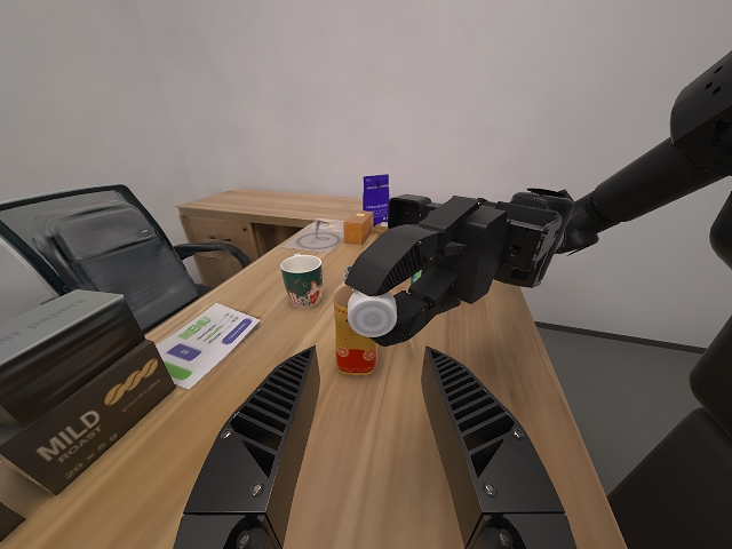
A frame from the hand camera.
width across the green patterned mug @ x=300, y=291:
82 millimeters.
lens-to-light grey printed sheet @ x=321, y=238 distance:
968 millimeters.
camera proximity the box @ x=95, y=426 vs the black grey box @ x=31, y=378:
The black grey box.
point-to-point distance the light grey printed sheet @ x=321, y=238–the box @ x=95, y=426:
741 millimeters.
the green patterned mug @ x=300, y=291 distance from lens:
570 millimeters.
